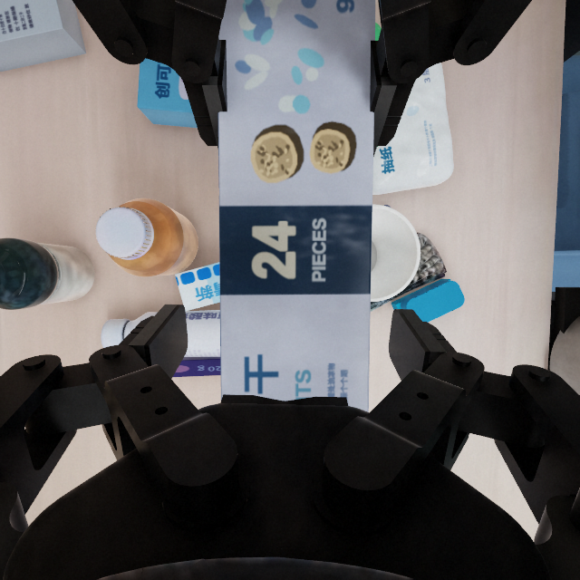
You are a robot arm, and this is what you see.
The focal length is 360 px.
Query: I need the actual distance from the blue toy block at (451, 294) to the orange bottle at (180, 244), not the on-screen one. Answer in m.
Result: approximately 0.270 m
Query: What distance is the blue toy block at (451, 294) from the camera at, in m?
Result: approximately 0.360 m
Query: So how far away from us is the spot at (420, 53) in this picture, in m?
Result: approximately 0.106 m
